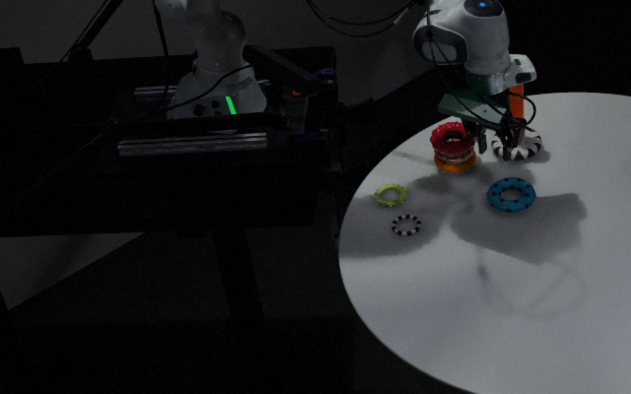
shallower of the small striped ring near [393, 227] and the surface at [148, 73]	the small striped ring near [393, 227]
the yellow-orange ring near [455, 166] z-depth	2.91 m
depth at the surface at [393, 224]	2.81 m
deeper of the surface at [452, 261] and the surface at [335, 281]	the surface at [335, 281]
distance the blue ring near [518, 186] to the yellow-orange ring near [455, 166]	0.15 m
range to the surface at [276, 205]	2.92 m
